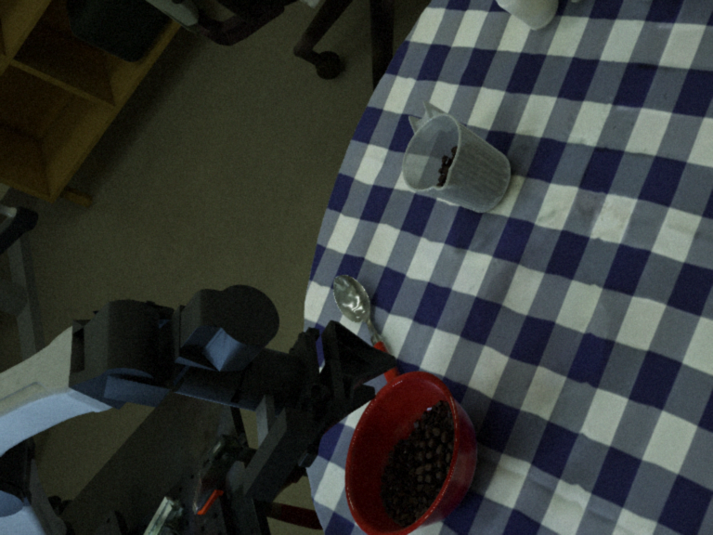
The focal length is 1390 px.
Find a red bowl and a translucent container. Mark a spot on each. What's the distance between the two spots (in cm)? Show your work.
Red bowl: at (363, 471), depth ≈ 138.9 cm
Translucent container: at (475, 186), depth ≈ 139.6 cm
Gap in the image plane ≈ 30.6 cm
Depth gap = 139.6 − 138.9 = 0.7 cm
Total distance = √(gap in the image plane² + depth gap²) = √(30.6² + 0.7²) = 30.6 cm
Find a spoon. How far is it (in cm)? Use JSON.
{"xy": [352, 307], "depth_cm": 155.2}
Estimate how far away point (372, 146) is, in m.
1.64
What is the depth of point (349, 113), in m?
3.11
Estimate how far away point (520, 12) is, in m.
1.45
